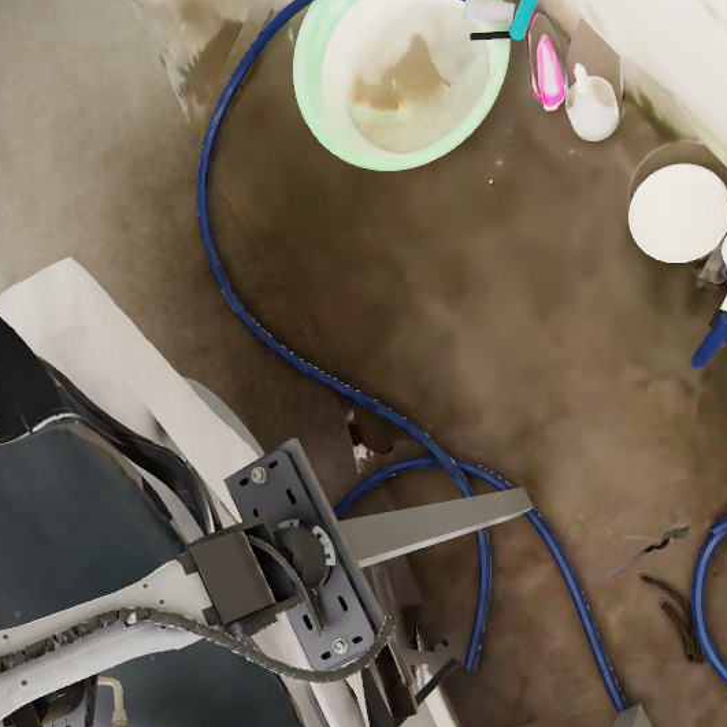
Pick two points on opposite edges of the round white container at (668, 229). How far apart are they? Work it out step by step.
Actual span ≈ 18.1 cm
Opposite edges: (679, 164), (679, 262)
Span in the image = 262 - 164 = 98 px
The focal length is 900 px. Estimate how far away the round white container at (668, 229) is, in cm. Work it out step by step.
Depth = focal length × actual span / span in the image = 900 × 18.1 / 98 = 166.2 cm
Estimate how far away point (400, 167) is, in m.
1.747
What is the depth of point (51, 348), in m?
1.341
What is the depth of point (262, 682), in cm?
115.8
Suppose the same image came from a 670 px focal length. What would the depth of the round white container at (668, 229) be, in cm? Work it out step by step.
Depth = focal length × actual span / span in the image = 670 × 18.1 / 98 = 123.7 cm
